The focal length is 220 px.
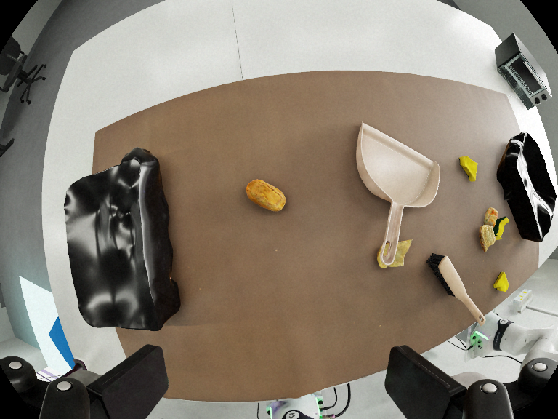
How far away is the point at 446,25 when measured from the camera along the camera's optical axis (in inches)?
20.66

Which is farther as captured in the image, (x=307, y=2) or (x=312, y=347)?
(x=307, y=2)

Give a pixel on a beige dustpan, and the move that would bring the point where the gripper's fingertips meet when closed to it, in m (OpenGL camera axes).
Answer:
(413, 182), offset (0.322, 0.128, -0.382)

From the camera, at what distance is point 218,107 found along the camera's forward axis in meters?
0.464

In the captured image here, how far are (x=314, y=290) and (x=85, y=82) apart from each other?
3.341 feet

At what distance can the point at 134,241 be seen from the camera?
1.210 feet

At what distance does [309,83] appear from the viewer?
0.471 metres

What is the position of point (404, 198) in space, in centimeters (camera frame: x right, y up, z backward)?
(29.2, 2.5, -45.5)

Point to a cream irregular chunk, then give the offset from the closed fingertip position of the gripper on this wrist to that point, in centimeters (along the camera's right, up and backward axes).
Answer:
[484, 239], offset (58.5, -2.1, -35.0)

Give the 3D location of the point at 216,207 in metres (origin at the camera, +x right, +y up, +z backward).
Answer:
(-0.129, 0.004, -0.446)

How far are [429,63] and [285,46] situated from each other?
482mm

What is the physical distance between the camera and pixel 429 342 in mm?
433

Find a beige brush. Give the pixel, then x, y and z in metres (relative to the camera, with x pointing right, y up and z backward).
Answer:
[454,281], at (0.426, -0.175, -0.395)

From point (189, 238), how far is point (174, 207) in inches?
3.02

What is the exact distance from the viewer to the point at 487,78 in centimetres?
50.7

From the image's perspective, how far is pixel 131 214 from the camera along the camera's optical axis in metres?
0.376

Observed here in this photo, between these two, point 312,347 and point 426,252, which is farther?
point 426,252

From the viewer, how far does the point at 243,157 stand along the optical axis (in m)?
0.454

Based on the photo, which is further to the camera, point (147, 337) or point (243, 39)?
point (243, 39)

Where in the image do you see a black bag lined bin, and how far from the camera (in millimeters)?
[115, 241], 361 millimeters

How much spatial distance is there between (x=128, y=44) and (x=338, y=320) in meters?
1.081
